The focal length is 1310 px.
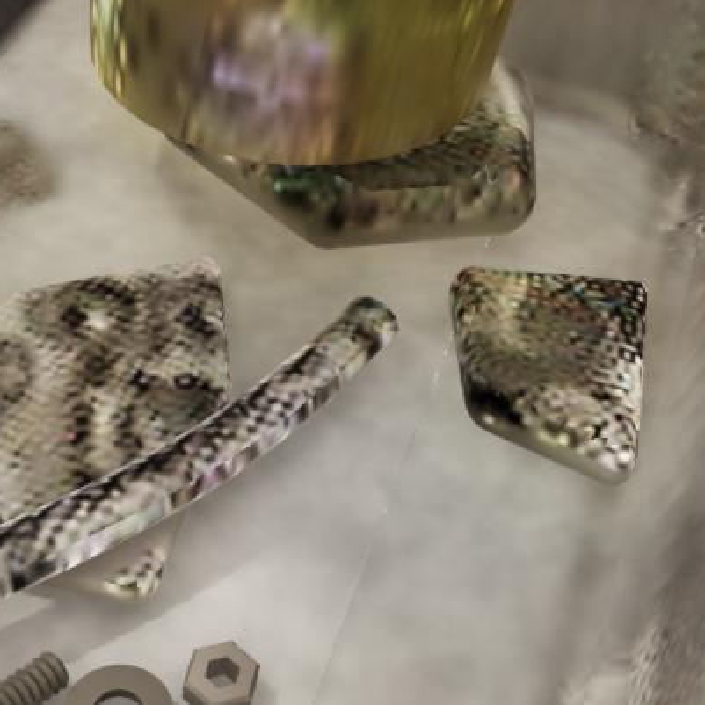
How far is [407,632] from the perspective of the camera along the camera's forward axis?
202 millimetres

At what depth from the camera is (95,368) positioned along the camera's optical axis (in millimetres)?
220

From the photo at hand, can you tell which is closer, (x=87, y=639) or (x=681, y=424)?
(x=87, y=639)

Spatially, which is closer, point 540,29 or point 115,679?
point 115,679

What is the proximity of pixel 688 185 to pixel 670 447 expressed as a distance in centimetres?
8.5

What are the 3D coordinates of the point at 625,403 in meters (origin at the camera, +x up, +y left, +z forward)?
(-0.009, -0.046, 0.222)

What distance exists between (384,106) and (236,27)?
31 mm

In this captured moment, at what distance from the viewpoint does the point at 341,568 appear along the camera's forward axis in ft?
0.678

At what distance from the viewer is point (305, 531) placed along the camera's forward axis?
0.211 metres

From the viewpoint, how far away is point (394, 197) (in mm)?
247

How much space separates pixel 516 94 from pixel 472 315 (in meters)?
0.061

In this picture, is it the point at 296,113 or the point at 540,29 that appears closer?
the point at 296,113

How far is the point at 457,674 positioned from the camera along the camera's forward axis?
0.198m

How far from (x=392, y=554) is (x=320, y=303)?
0.189 feet

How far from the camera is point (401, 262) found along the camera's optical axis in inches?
10.24

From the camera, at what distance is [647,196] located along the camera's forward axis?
0.948 feet

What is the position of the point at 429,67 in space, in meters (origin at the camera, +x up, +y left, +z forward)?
(0.049, -0.013, 0.225)

